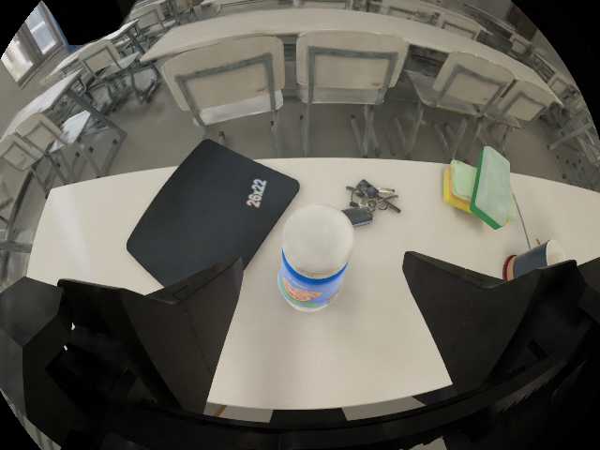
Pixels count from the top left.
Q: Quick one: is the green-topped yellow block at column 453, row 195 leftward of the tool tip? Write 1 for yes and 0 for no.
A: 0
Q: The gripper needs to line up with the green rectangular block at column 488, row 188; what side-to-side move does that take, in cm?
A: Measured left/right from the fingertips, the green rectangular block at column 488, row 188 sits 29.2 cm to the right.
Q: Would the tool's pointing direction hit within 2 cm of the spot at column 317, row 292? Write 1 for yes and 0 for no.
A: 0
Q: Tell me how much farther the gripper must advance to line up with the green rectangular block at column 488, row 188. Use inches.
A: The remaining forward travel before the fingers are even with the green rectangular block at column 488, row 188 is 7.7 in.
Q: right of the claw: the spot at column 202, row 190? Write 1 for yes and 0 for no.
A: 0
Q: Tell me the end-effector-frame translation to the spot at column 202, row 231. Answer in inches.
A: The hand-frame displacement from the fingertips to the spot at column 202, row 231 is 6.5 in to the left, 2.6 in down and 9.0 in forward.
